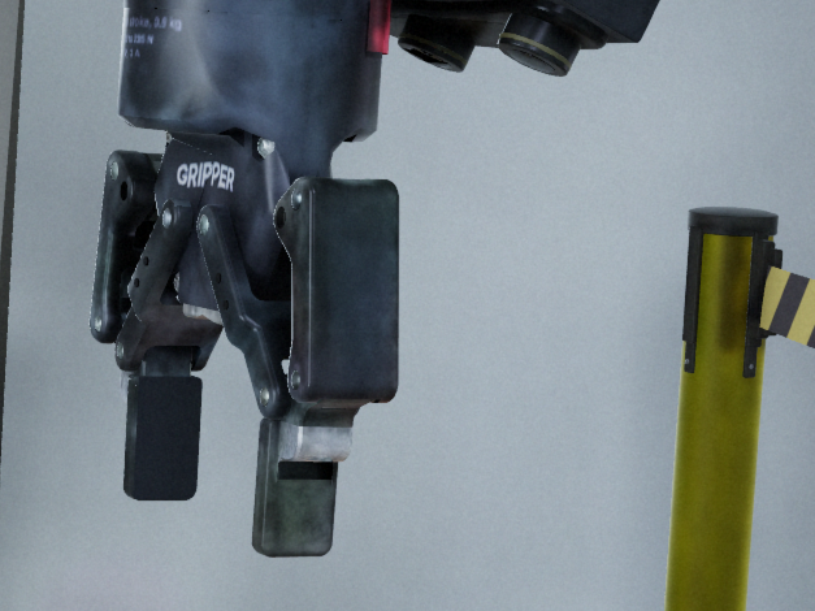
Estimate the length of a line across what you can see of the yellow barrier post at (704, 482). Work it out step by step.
Physical size ≈ 6.3 cm
Edge pixels: (672, 480), (755, 486)
Apparent size = √((755 − 672)² + (486 − 480)²) = 83 px
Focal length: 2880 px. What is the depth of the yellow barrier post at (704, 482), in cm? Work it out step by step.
Depth = focal length × physical size / apparent size = 2880 × 6.3 / 83 = 218.6 cm
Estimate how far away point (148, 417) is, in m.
0.863
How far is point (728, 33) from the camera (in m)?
2.520
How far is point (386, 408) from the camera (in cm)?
272.1
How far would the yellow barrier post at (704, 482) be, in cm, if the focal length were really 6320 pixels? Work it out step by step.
Depth = focal length × physical size / apparent size = 6320 × 6.3 / 83 = 479.7 cm
